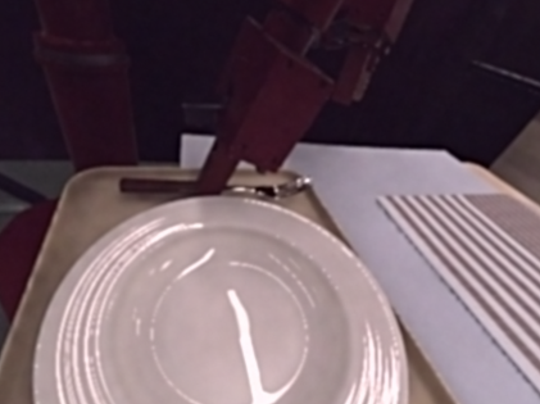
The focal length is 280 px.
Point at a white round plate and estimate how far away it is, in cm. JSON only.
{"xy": [246, 403], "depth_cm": 15.9}
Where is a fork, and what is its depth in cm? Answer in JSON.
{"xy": [128, 187], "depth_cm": 27.3}
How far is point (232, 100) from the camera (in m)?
0.219
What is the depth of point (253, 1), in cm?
111.1
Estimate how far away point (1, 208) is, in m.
1.080
